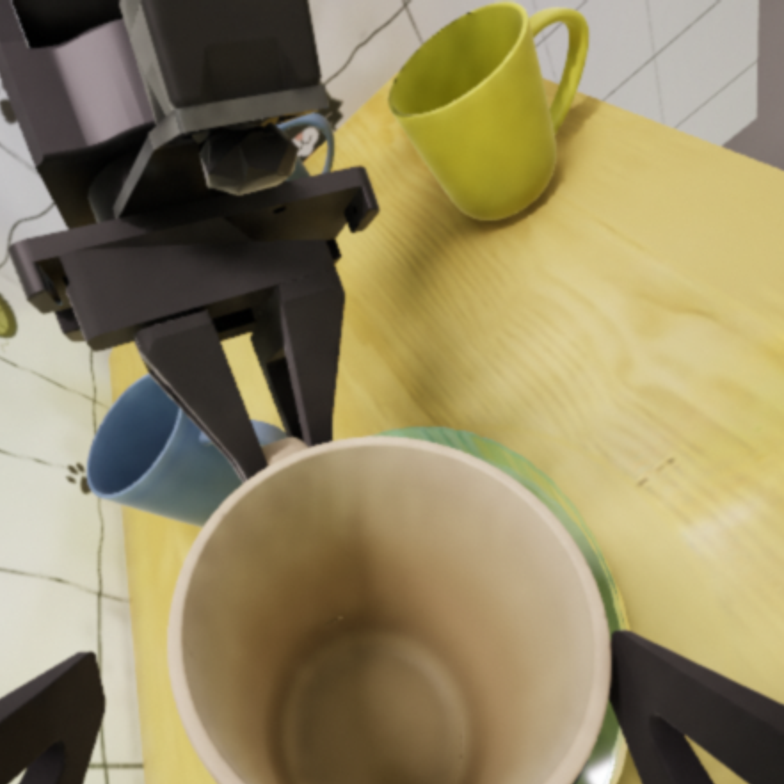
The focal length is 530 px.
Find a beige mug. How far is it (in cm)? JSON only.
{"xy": [438, 624], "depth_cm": 18.4}
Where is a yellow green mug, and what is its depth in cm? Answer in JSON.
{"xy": [477, 114], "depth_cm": 29.8}
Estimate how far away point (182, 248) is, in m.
0.142
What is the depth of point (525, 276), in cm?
34.2
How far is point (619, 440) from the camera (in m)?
0.264
